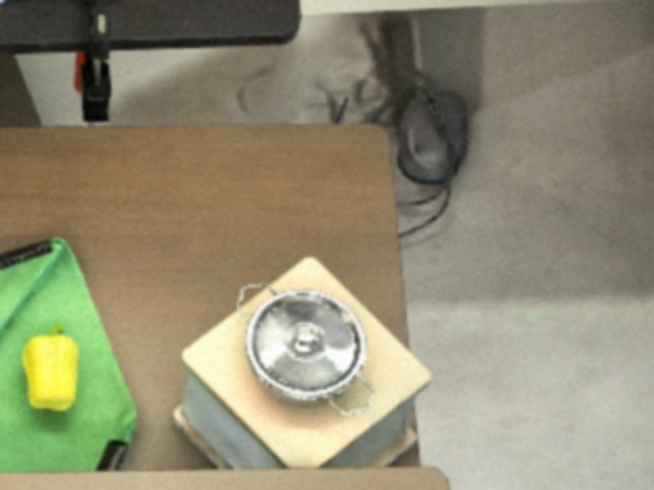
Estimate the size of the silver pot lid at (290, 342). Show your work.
Real size ≈ 9.9 cm
Opposite edges: (245, 342), (366, 342)
Size in the image = 366 - 245 = 121 px
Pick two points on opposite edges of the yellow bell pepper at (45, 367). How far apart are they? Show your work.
Real size ≈ 4.4 cm
Opposite edges: (25, 367), (77, 367)
Size in the image = 77 - 25 = 52 px
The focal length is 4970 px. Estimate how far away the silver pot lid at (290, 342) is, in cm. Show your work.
Depth = focal length · real size / size in the image = 4970 · 9.9 / 121 = 406.6 cm
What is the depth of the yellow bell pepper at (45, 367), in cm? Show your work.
Depth = focal length · real size / size in the image = 4970 · 4.4 / 52 = 420.5 cm
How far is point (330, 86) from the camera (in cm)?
516.9
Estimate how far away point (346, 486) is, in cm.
398.3
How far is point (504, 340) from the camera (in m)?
5.019
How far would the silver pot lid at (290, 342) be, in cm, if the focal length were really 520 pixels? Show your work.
Depth = focal length · real size / size in the image = 520 · 9.9 / 121 = 42.5 cm
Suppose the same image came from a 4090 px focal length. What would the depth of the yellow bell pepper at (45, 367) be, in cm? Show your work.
Depth = focal length · real size / size in the image = 4090 · 4.4 / 52 = 346.1 cm
